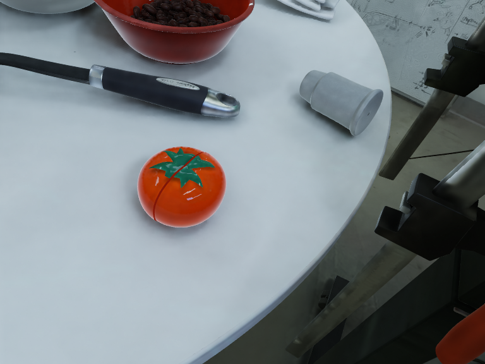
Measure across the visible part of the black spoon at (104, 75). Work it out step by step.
Physical span: about 19.3 cm
Edge pixels: (13, 53), (239, 110)
Span in the image = sqrt((239 - 13)^2 + (110 - 53)^2) = 233 px
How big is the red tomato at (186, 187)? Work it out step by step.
Physical span: about 5.6 cm
Edge pixels: (137, 187), (225, 187)
Span in the image = 225 - 137 = 88 px
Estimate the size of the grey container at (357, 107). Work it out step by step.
Physical span: about 7.5 cm
Edge pixels: (307, 73), (373, 116)
Span in the image = sqrt((373 - 307)^2 + (116 - 73)^2) = 79 px
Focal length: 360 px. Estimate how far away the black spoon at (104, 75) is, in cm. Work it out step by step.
Depth = focal length * physical span / span in the image = 360 * 19.3 / 233 = 29.8 cm
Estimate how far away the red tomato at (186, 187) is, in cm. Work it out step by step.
Depth = focal length * physical span / span in the image = 360 * 5.6 / 88 = 22.9 cm
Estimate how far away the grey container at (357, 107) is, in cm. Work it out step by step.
Depth = focal length * physical span / span in the image = 360 * 7.5 / 79 = 34.2 cm
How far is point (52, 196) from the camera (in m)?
0.252
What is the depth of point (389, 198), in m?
1.286
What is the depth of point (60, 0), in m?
0.381
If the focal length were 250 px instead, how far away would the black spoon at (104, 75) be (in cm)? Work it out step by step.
Depth = focal length * physical span / span in the image = 250 * 19.3 / 233 = 20.7 cm
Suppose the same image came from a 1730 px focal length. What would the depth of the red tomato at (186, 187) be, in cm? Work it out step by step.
Depth = focal length * physical span / span in the image = 1730 * 5.6 / 88 = 110.1 cm
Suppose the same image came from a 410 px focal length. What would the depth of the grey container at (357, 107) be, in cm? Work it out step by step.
Depth = focal length * physical span / span in the image = 410 * 7.5 / 79 = 38.9 cm
